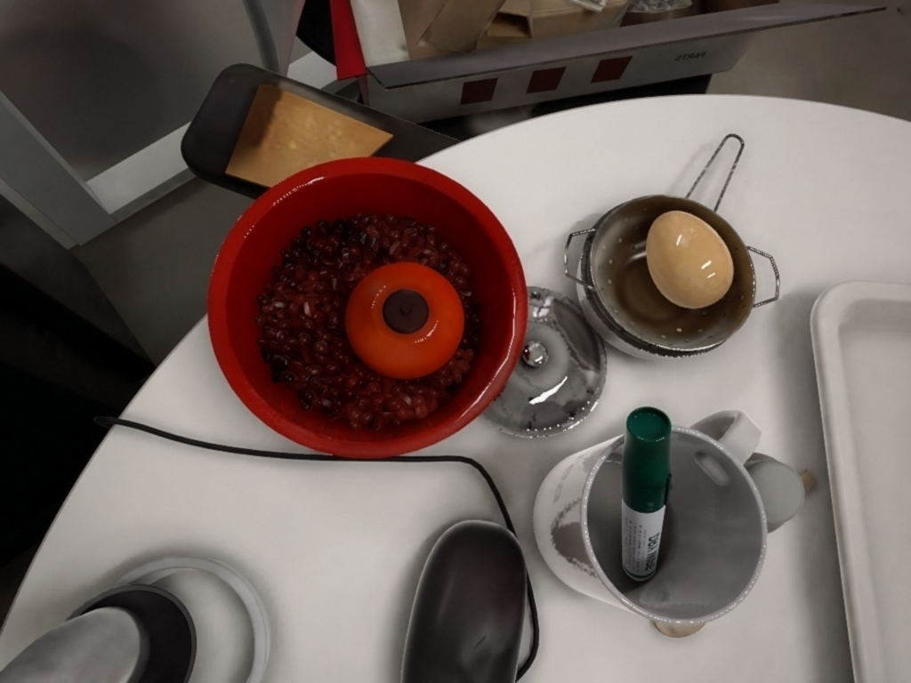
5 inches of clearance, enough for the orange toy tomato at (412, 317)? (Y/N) Y.
